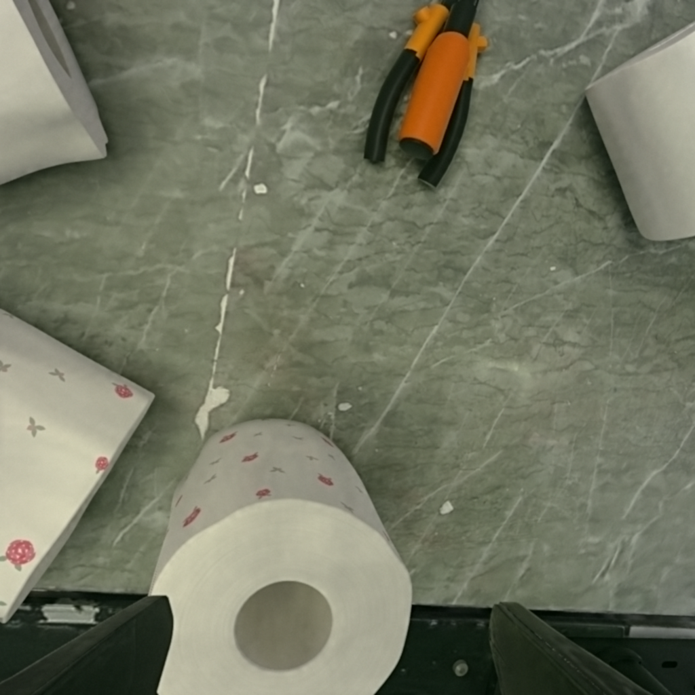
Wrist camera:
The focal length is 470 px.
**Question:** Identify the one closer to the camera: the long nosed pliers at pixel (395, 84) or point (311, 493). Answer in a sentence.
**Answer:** For the long nosed pliers at pixel (395, 84) versus point (311, 493), closer to the camera is point (311, 493).

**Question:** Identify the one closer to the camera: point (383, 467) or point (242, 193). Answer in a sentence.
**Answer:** For point (383, 467) versus point (242, 193), closer to the camera is point (242, 193).

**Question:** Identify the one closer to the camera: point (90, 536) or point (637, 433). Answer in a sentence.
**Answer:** For point (90, 536) versus point (637, 433), closer to the camera is point (90, 536).

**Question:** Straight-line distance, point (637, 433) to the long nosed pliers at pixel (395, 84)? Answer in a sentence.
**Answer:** Measured in 3D, the distance from point (637, 433) to the long nosed pliers at pixel (395, 84) is 303 millimetres.

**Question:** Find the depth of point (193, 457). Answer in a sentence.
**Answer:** Point (193, 457) is at a depth of 285 millimetres.

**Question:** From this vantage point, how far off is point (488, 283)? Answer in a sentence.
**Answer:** The camera is separated from point (488, 283) by 314 millimetres.

